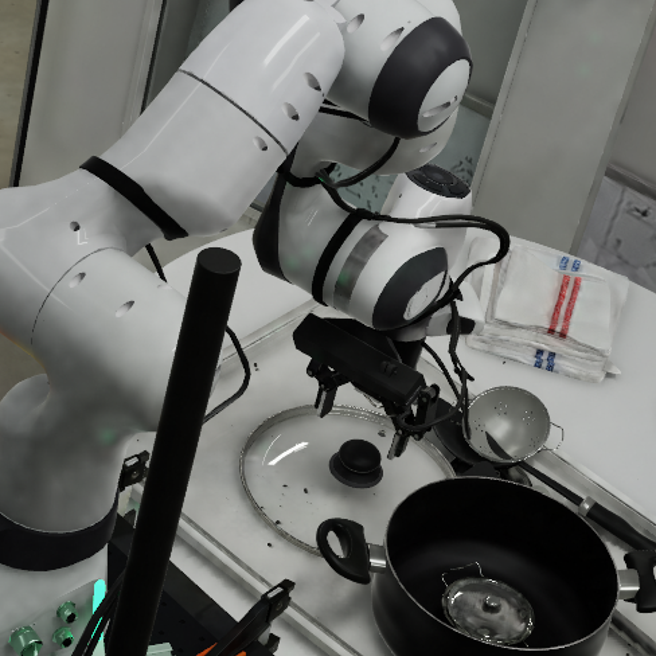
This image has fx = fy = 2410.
Input: Roughly how far is the folded white towel at column 590, row 374 from the spot at column 140, row 28 in the actual scene? I need it in feet. Use a full sentence.
Output: A string stretched from the folded white towel at column 590, row 374 to the spot at column 140, row 28 would measure 4 ft.
Input: What's the camera's distance to the folded white towel at column 590, row 374? I need it in feet. Use a full sentence.
Output: The depth at the folded white towel at column 590, row 374 is 9 ft.
Input: How far away does the black pot at column 422, row 542 sit from the point where this was shot? I need it in feet. Use a full sentence.
Output: The estimated depth of the black pot at column 422, row 542 from the camera is 8 ft.
Input: How far is the spot at column 140, row 28 beyond the spot at column 442, row 543 as seen from the camera? I need it in feet. Use a full sentence.
Output: From the viewpoint, the spot at column 140, row 28 is farther than the spot at column 442, row 543 by approximately 4 ft.
Input: what is distance of the spot at column 352, row 554 to the camera
I need it in feet. Use a full sentence.
Output: The spot at column 352, row 554 sits 8 ft from the camera.
